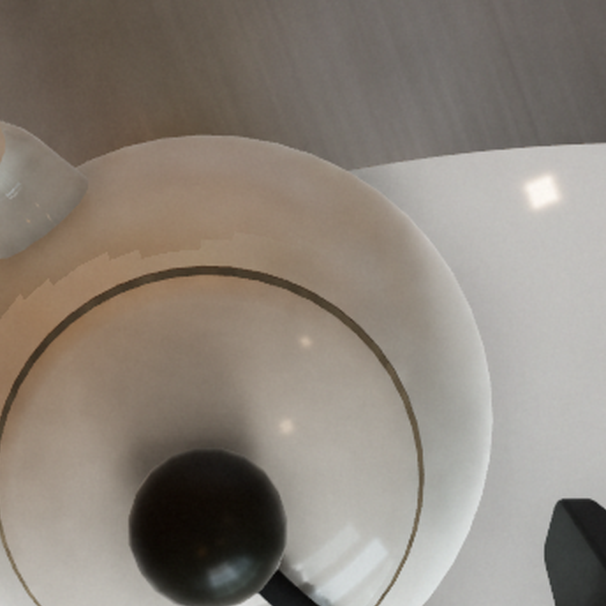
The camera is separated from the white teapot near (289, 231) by 4.1 in.
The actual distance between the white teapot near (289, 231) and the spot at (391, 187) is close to 2.2 in.
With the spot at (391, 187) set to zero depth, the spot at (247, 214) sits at -2.0 in.
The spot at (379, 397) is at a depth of 3.8 in.
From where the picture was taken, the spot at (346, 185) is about 4.7 in away.
